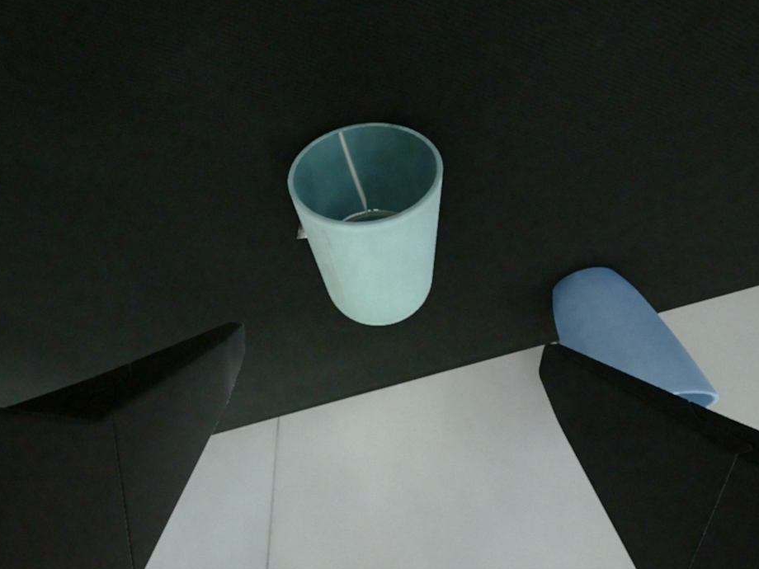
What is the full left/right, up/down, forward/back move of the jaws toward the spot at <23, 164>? left: 193 millimetres, up: 46 millimetres, forward: 109 millimetres
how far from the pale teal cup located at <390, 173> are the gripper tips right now ~129 millimetres
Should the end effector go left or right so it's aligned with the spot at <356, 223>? left
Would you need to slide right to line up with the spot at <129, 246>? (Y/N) N
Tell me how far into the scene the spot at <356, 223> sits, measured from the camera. ~155 millimetres
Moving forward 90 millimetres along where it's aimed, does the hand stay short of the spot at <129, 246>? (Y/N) Y
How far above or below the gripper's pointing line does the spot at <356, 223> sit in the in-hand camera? up: 26 millimetres
